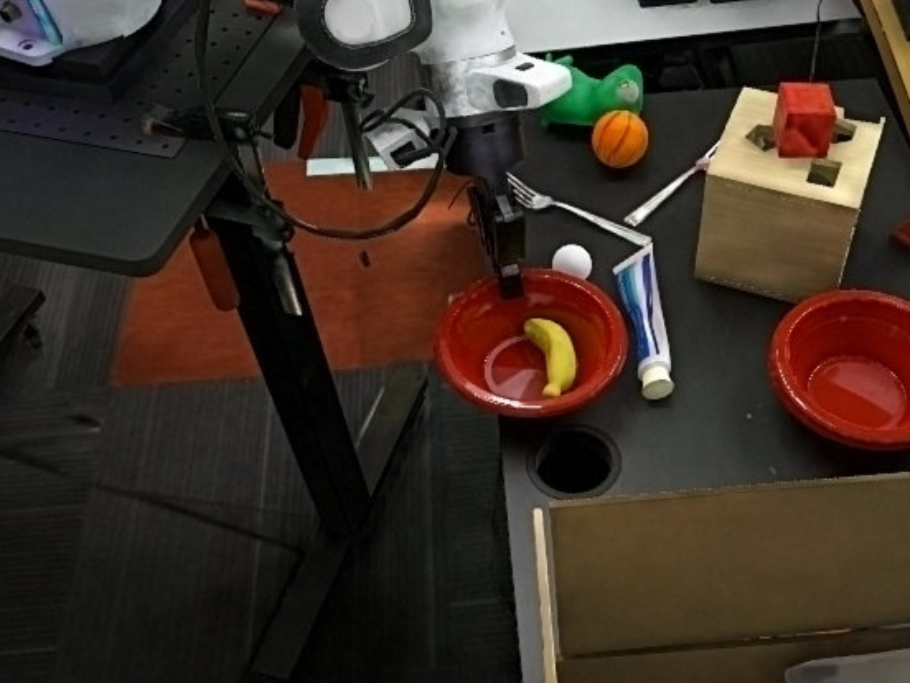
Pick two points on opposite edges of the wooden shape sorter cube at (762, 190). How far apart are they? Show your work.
Real size: about 14.3 cm
Edges: (705, 176), (858, 215)
Size in pixels = sqrt((858 - 705)^2 + (215 - 176)^2) = 158 px
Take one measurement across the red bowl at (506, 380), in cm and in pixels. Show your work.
Real size: about 17.6 cm
Edges: (433, 343), (628, 343)
Size in pixels = 628 - 433 = 195 px
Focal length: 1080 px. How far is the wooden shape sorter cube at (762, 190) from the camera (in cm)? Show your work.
Depth = focal length * real size / size in pixels = 1080 * 14.3 / 158 = 97.7 cm
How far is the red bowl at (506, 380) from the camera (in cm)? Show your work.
Depth = focal length * real size / size in pixels = 1080 * 17.6 / 195 = 97.5 cm
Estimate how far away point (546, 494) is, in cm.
95.4
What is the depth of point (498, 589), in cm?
170.3
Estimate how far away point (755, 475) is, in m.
0.965
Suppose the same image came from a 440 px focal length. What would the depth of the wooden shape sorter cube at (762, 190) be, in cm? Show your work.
Depth = focal length * real size / size in pixels = 440 * 14.3 / 158 = 39.8 cm
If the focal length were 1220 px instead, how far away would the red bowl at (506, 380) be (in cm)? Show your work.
Depth = focal length * real size / size in pixels = 1220 * 17.6 / 195 = 110.1 cm
